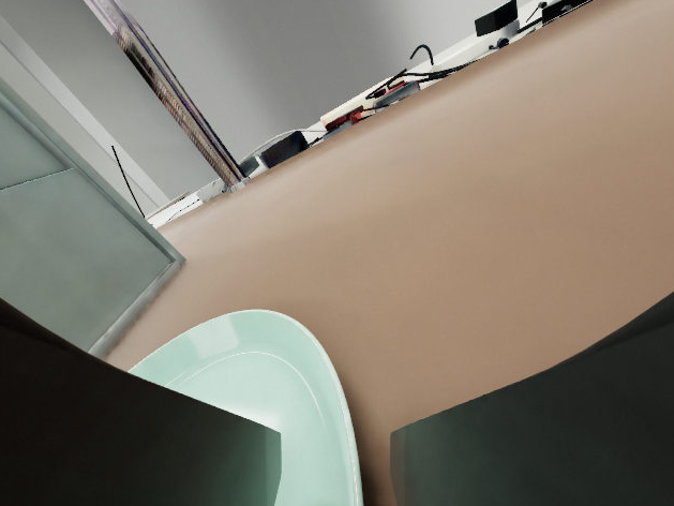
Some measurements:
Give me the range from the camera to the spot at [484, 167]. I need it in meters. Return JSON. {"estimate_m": 0.182}
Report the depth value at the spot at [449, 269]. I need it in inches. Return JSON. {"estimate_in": 4.9}
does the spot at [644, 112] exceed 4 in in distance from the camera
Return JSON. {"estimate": true}
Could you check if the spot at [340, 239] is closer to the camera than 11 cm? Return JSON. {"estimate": false}
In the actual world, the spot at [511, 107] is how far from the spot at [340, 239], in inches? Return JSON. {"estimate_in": 8.2}
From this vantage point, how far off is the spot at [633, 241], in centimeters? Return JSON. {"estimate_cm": 9.3}
